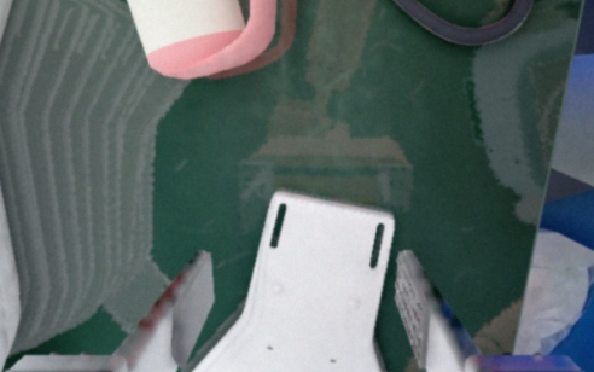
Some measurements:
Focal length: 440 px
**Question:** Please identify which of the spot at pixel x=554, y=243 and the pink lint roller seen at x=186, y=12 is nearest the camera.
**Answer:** The pink lint roller seen at x=186, y=12

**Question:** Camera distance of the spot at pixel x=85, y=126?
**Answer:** About 23.7 cm

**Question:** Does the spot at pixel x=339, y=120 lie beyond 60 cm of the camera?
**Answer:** No

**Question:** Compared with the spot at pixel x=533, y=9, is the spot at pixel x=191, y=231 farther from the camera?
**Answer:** Yes

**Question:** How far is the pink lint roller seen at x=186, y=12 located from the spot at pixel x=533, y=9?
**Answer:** About 15.8 cm

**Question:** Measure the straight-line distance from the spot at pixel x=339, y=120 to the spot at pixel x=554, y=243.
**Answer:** About 88.3 cm

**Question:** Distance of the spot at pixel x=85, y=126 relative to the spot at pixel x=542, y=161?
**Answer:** About 23.9 cm

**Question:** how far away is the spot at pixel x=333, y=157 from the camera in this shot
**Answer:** About 22.9 cm

